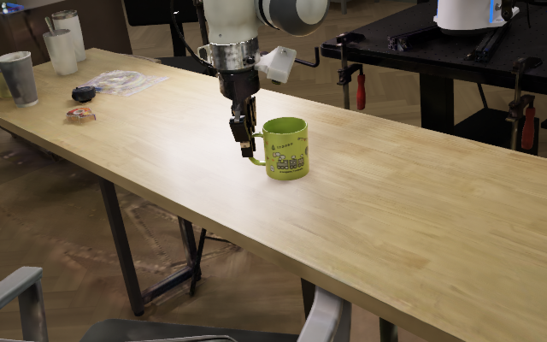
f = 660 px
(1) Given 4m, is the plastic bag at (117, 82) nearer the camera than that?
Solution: yes
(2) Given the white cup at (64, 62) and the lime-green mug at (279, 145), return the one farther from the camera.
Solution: white cup
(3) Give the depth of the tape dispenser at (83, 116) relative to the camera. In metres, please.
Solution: 1.64
